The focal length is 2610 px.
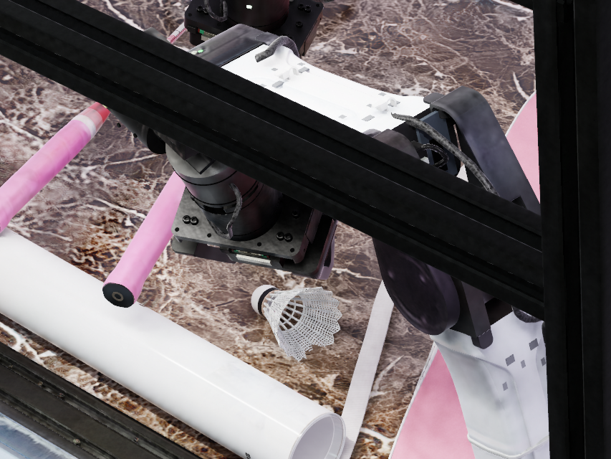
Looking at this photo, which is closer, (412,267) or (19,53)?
(19,53)

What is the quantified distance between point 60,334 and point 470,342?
592mm

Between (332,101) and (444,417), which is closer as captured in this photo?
(332,101)

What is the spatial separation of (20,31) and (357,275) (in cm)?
94.4

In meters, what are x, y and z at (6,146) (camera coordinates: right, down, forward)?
(-0.273, -0.076, 2.380)

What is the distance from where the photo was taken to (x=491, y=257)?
3.691ft

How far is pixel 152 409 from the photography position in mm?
2097

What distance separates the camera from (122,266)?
2.047 m

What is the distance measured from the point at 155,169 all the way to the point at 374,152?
1.169 meters

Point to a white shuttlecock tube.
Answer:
[167,371]

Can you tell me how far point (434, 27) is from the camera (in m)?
2.461

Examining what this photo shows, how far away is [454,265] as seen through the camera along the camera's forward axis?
3.763ft

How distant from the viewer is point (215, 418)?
201.5 centimetres

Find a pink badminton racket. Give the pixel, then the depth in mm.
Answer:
[121,288], 2032 mm

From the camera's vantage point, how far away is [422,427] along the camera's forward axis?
201.2 centimetres

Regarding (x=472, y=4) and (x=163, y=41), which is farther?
(x=472, y=4)

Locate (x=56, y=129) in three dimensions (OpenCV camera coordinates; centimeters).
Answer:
(-22.8, -9.2, 239.3)

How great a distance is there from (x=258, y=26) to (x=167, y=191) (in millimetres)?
156

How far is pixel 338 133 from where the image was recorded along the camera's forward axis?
1191 millimetres
